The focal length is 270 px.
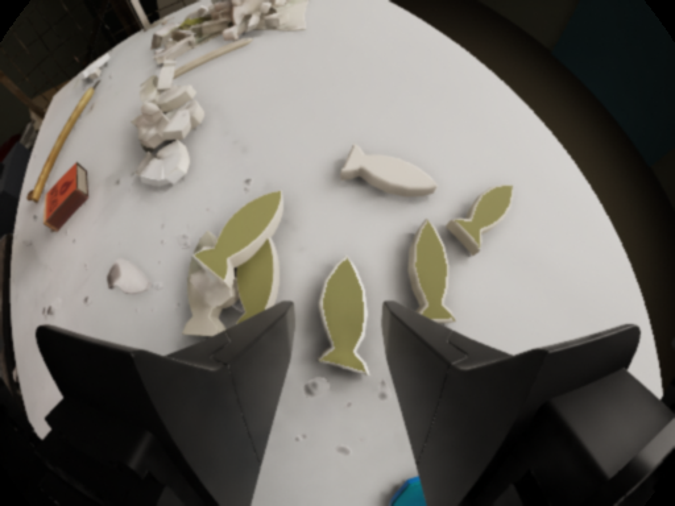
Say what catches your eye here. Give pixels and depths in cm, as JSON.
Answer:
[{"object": "orange matchbox", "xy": [59, 207], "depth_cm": 14.9}]

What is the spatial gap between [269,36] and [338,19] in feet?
0.261

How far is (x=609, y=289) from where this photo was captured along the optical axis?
0.135 meters

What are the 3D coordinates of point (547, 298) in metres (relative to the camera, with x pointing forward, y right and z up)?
(0.136, 0.133, -0.029)

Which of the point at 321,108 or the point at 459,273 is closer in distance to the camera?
the point at 459,273

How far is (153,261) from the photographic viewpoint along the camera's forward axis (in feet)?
0.492

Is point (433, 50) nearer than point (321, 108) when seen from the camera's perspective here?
No

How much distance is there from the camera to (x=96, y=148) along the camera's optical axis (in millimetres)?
187

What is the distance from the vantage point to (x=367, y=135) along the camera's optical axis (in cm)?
17.2

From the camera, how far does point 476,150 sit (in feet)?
0.551

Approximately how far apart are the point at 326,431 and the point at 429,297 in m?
0.087

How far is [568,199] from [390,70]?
0.590 feet

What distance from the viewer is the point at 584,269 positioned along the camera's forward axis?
140 mm

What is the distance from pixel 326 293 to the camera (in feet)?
0.427

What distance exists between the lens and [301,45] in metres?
0.210

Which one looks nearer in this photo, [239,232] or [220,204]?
[239,232]

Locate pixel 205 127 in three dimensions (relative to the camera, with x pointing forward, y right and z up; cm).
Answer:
(18.1, -10.3, 9.8)

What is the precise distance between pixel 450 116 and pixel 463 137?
0.022 m
